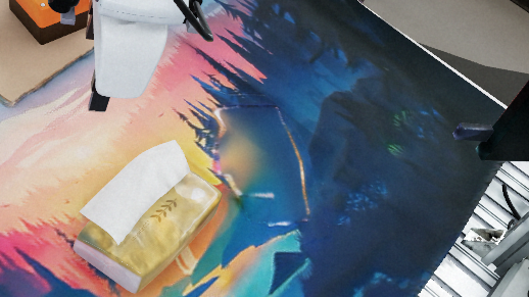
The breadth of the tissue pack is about 5.6 inches.
